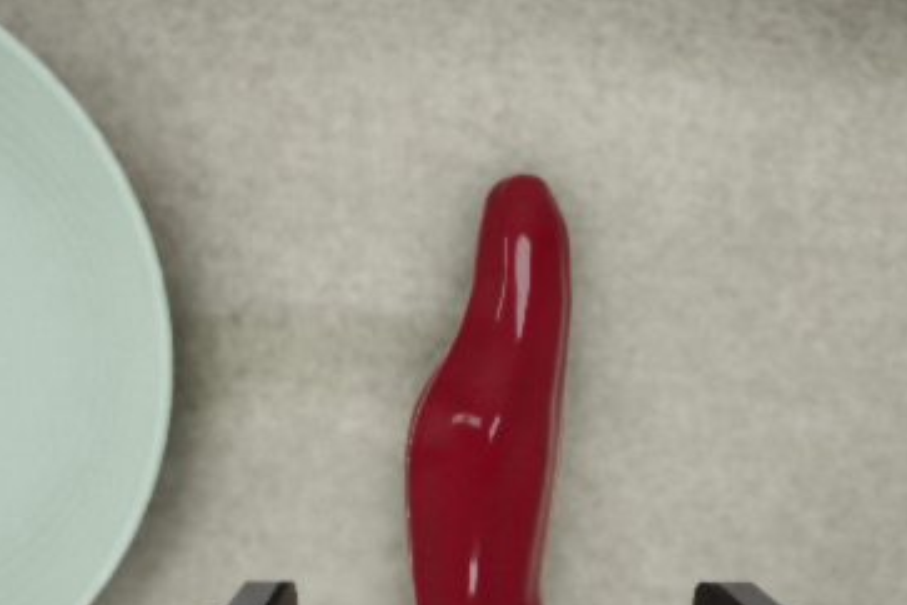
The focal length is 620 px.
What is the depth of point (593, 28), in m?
0.183
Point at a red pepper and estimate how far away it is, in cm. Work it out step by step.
Location: (493, 593)
Edges: (404, 481), (557, 486)
Apparent size = √((557 - 404)² + (486 - 481)²) = 153 px
Actual size ≈ 3.9 cm
Distance = focal length · actual size / apparent size = 620 · 3.9 / 153 = 15.8 cm
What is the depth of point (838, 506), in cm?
19.0
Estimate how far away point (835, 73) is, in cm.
18.4
